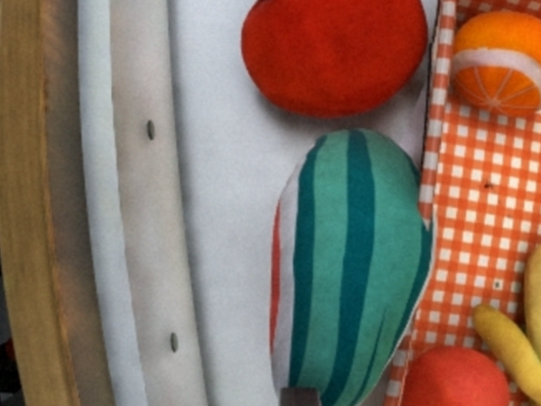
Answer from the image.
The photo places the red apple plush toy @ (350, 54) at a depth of 191 mm.
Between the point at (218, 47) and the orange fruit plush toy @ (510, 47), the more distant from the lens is the point at (218, 47).
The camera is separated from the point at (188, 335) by 239 mm.
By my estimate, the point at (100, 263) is 166 mm from the camera.
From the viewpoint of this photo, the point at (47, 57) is 144 mm away.
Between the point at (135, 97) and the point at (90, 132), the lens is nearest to the point at (90, 132).
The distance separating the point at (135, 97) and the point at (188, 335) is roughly 116 mm.
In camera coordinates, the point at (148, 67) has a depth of 218 mm.
